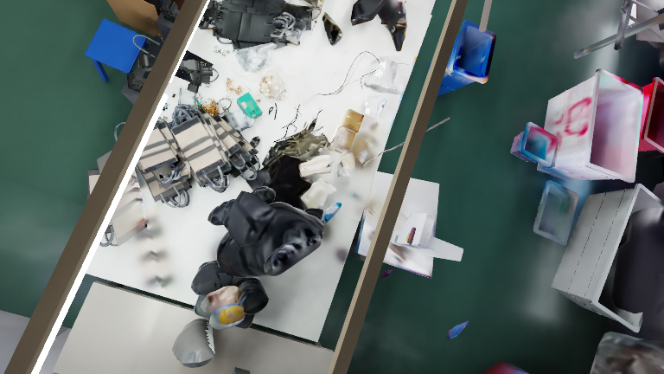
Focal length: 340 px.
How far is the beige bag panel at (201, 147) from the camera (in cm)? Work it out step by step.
Real size ≈ 19.2 cm
Endpoints: (185, 157), (213, 141)
Size in pixels = sqrt((213 - 185)^2 + (157 - 141)^2) = 32 px
Distance from the camera = focal length * real size / size in pixels = 340 * 19.2 / 32 = 204.0 cm
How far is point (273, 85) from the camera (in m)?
2.351
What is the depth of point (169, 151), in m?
2.018
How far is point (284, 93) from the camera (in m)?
2.413
